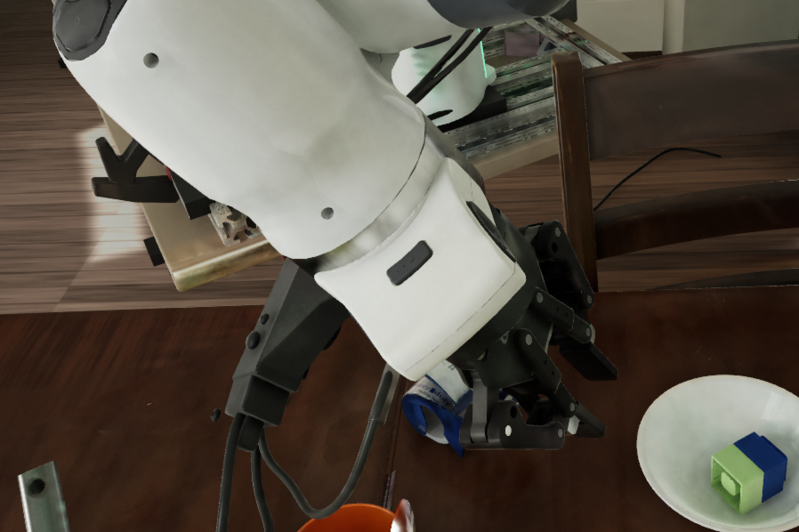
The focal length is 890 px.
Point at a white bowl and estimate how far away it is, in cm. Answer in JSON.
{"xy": [728, 418], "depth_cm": 66.3}
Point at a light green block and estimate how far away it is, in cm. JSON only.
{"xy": [743, 479], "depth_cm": 59.0}
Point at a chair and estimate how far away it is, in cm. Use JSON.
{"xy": [788, 95], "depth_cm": 79.0}
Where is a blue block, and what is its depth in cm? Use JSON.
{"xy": [772, 480], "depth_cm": 60.4}
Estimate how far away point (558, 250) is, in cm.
49.8
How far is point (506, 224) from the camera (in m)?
0.430
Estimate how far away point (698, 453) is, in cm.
64.9
